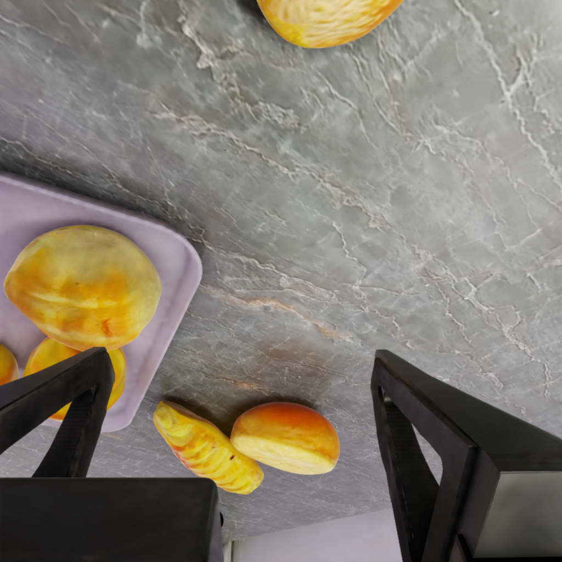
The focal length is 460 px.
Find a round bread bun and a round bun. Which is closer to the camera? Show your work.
Round bread bun: at (71, 270), depth ≈ 23.0 cm
Round bun: at (294, 434), depth ≈ 36.9 cm
Depths: 23.0 < 36.9
Closer to the camera: round bread bun
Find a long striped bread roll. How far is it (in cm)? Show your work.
Pixel: (202, 449)
Edge pixels: (187, 468), (221, 430)
Apparent size = √((221 - 187)² + (468 - 430)²) = 51 px
Physical size ≈ 4.5 cm
Distance = focal length · physical size / apparent size = 460 · 4.5 / 51 = 40.6 cm
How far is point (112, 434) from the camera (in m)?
0.461
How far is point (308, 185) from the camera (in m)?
0.243
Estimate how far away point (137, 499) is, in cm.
6.9
